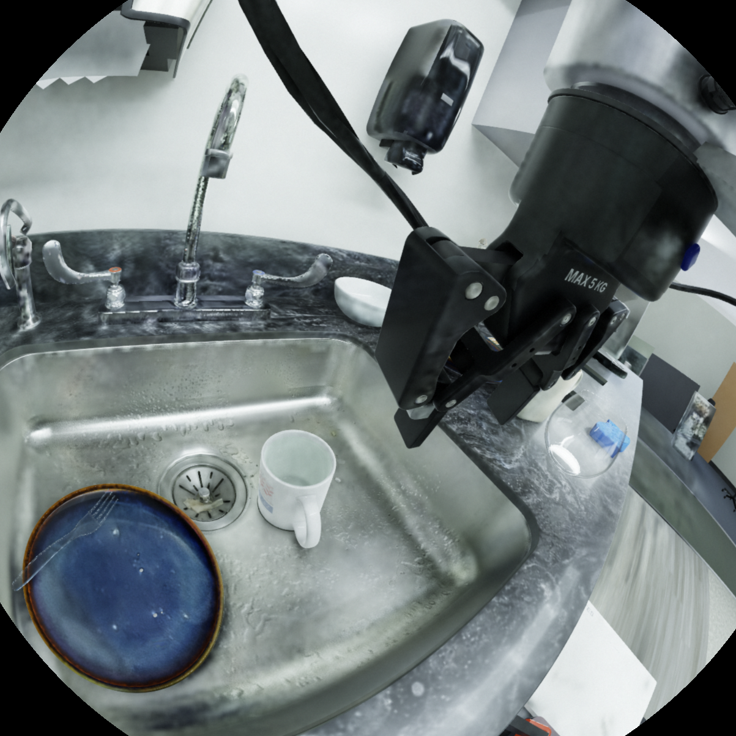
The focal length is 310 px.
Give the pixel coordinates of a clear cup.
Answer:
(572,426)

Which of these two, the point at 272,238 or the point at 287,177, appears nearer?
the point at 287,177

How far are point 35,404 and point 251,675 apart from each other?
405mm

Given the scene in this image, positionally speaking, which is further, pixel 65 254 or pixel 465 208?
pixel 465 208

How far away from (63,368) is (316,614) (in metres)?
0.41

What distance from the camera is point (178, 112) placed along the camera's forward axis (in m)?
0.25

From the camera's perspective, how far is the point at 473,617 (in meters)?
0.16

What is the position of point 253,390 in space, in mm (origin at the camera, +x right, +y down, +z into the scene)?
(-174, 34, 443)

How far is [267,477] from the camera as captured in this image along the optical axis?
28.1cm

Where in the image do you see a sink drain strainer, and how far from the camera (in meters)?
(191,492), 0.331 meters

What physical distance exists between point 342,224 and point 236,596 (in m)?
0.57

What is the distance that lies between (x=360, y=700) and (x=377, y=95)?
0.70m

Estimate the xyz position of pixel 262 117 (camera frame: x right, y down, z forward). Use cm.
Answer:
(-15.4, -35.7, 31.5)

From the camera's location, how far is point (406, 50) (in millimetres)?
303

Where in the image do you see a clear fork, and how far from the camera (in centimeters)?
(90, 522), 20.0 centimeters

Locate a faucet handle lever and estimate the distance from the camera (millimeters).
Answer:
(58, 271), 213 millimeters

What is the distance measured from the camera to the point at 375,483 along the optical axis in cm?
42.4

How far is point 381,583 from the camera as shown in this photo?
29.3cm

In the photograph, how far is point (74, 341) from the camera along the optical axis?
0.789 ft

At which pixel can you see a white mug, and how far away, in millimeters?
(295,486), 273 millimeters

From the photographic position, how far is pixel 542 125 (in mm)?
69
